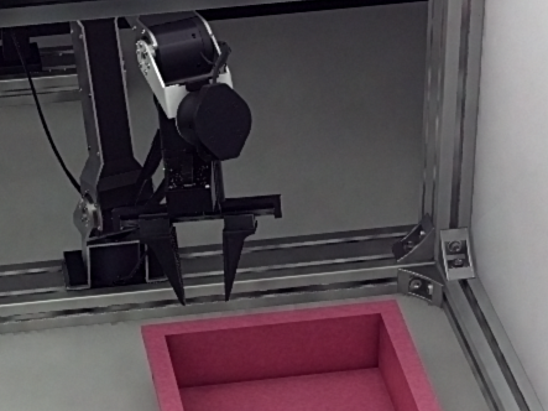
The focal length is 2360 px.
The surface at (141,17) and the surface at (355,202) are 62 centimetres apart.
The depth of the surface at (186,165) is 225 centimetres.
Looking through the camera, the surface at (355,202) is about 284 centimetres away.
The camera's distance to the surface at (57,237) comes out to 277 centimetres.
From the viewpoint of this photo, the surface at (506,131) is 247 centimetres away.
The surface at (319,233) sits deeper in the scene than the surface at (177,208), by 54 centimetres.
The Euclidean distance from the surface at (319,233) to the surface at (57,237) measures 31 centimetres.
